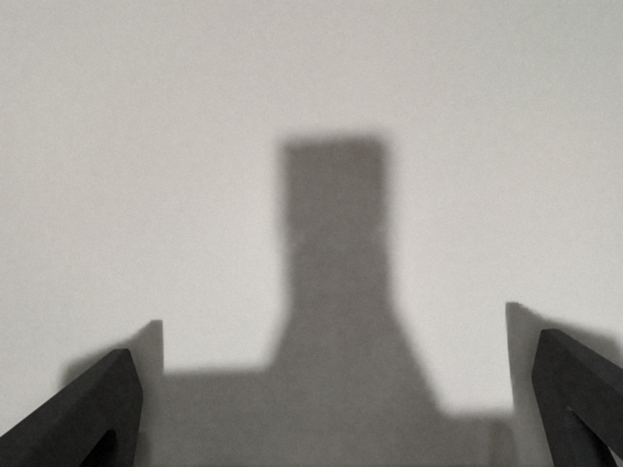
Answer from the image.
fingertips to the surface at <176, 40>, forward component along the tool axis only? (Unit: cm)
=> ~6 cm
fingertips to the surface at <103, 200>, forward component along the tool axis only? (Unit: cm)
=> ~4 cm
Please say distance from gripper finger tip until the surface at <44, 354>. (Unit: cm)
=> ~7 cm
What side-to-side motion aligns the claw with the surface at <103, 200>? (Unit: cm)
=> 5 cm left
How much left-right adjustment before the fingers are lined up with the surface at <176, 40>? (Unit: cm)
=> 4 cm left
